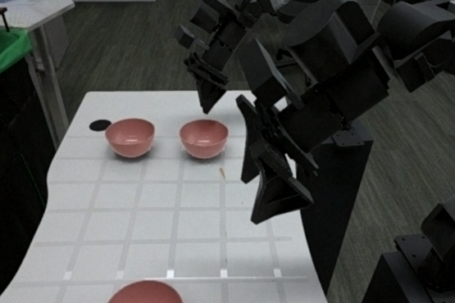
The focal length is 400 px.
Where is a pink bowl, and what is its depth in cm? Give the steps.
Position in the image: (199, 140)
Opposite edges: (180, 138), (227, 138)
Span in the image = 227 - 180 = 47 px
Physical span ~ 10.8 cm
Depth = focal length * physical span / span in the image = 400 * 10.8 / 47 = 91.9 cm
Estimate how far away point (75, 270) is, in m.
0.696
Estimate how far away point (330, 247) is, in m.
1.281
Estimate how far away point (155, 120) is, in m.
1.081
